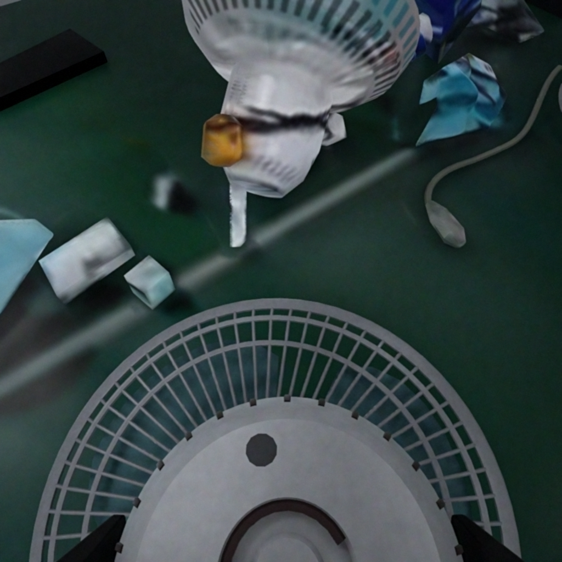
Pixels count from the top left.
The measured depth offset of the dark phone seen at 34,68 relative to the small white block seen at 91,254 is 0.171 metres.
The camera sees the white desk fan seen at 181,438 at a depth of 0.213 metres.
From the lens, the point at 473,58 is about 0.484 metres away.
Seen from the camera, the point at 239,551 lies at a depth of 0.075 metres.
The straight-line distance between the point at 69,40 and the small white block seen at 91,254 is 0.393 metres.
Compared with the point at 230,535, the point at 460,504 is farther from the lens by 0.117 metres.
